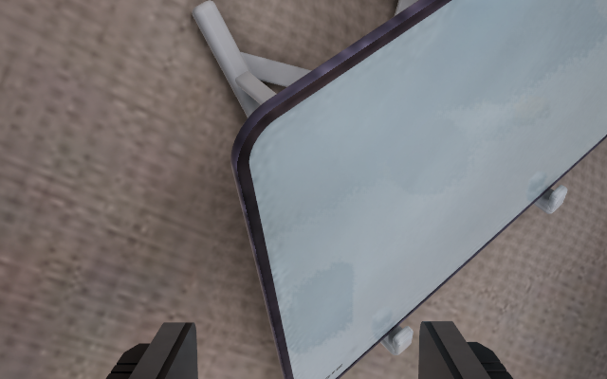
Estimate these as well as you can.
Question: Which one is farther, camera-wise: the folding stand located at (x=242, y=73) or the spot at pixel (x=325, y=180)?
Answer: folding stand located at (x=242, y=73)

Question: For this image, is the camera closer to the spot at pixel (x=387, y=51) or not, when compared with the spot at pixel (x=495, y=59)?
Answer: Yes

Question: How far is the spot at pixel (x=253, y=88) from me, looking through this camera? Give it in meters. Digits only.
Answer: 0.328

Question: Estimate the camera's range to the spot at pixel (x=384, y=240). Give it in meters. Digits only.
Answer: 0.279

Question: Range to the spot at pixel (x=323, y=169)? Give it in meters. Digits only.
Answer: 0.207

